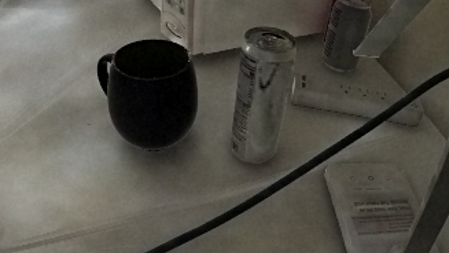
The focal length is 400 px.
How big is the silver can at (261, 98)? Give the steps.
True size ≈ 15.9 cm
Edges: (252, 163), (272, 27)
Size in the image = √((272 - 252)² + (163 - 27)²) = 137 px
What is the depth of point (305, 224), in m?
0.42
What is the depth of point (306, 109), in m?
0.58
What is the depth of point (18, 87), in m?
0.56
